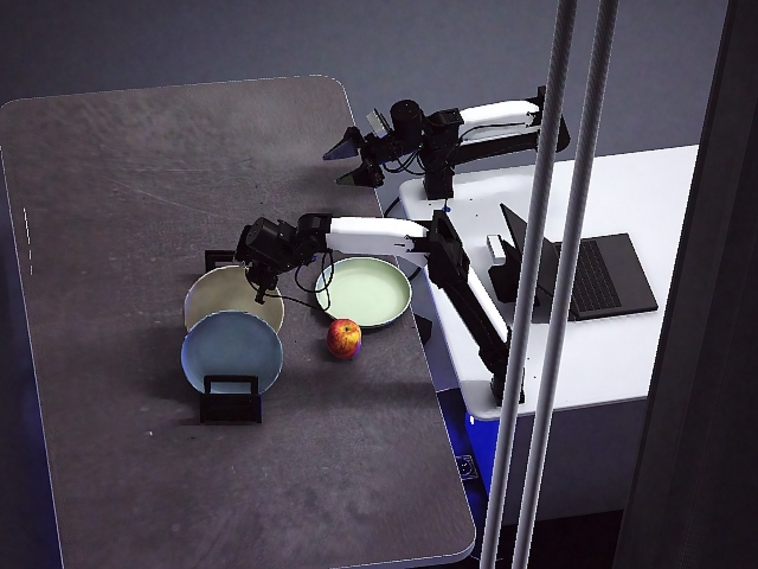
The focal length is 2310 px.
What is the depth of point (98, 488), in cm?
432.1
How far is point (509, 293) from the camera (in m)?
4.732
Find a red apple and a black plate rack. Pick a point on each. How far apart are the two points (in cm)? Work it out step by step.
Red apple: pixel (342, 331), depth ≈ 455.6 cm
Black plate rack: pixel (242, 410), depth ≈ 442.8 cm
Difference across the image ≈ 24.3 cm
Depth difference = 455.6 − 442.8 = 12.8 cm
Straight-line distance = √(difference across the image² + depth difference²) = √(24.3² + 12.8²) = 27.5 cm
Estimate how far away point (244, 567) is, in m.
4.211
